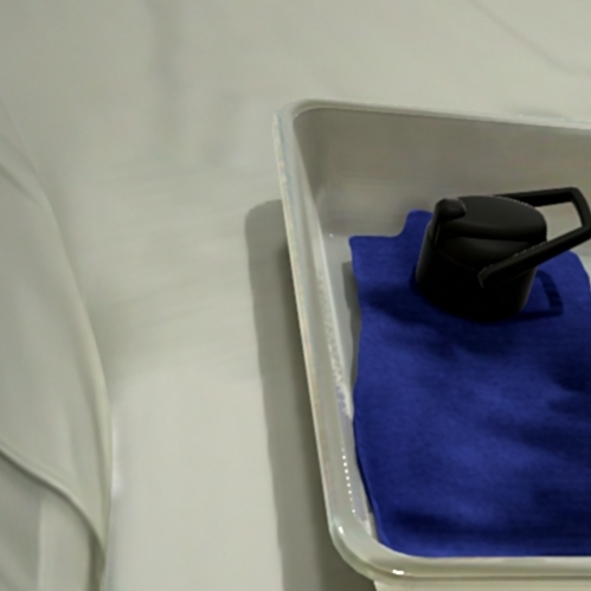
Prompt: Distance between pixel x=532, y=511 and pixel x=316, y=334 please
A. 6.9 centimeters
B. 10.7 centimeters
Response: B

Prompt: Distance between pixel x=394, y=539 and pixel x=566, y=573 please
A. 52.6 centimeters
B. 27.3 centimeters
C. 14.2 centimeters
D. 7.4 centimeters
Response: D

Prompt: Distance between pixel x=584, y=307 and pixel x=353, y=116 please
A. 8.1 centimeters
B. 25.6 centimeters
C. 45.4 centimeters
D. 14.4 centimeters
Response: D

Prompt: Depth of pixel x=566, y=573 from the viewer?
A. 39.5 centimeters
B. 26.6 centimeters
C. 12.1 centimeters
D. 18.0 centimeters
Response: A

Prompt: How far away does pixel x=353, y=116 sit from the point where this was shot?
A. 110.7 centimeters
B. 60.7 centimeters
Response: B

Prompt: camera to pixel x=532, y=511 distance pls
A. 161.5 centimeters
B. 46.6 centimeters
C. 300.6 centimeters
D. 86.7 centimeters
Response: B

Prompt: I need to know which is nearer the camera, pixel x=584, y=307 or pixel x=316, y=334.
A. pixel x=316, y=334
B. pixel x=584, y=307
Response: A

